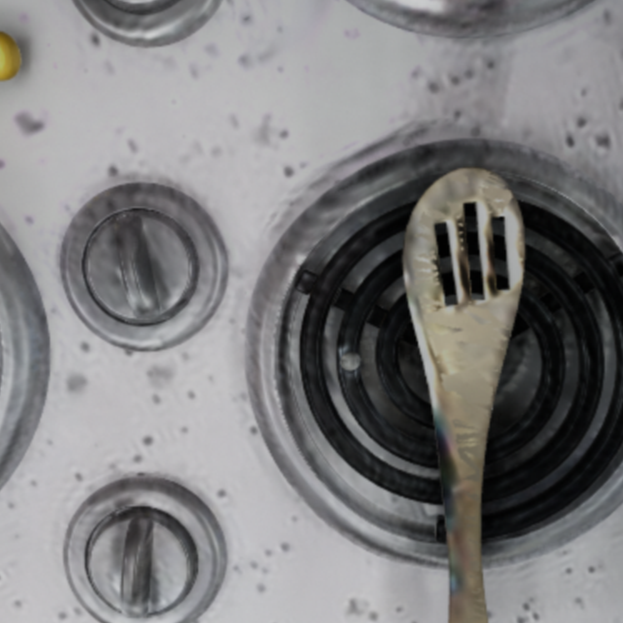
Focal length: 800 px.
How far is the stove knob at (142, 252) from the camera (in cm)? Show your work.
True span ≈ 3.5 cm
Edges: (142, 210), (142, 323)
Span in pixels = 323 − 210 = 113 px
Distance from the camera = focal length × true span ÷ span in pixels = 800 × 3.5 ÷ 113 = 24.8 cm
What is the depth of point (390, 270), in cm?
23.5
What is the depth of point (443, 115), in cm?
24.8
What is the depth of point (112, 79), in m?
0.253
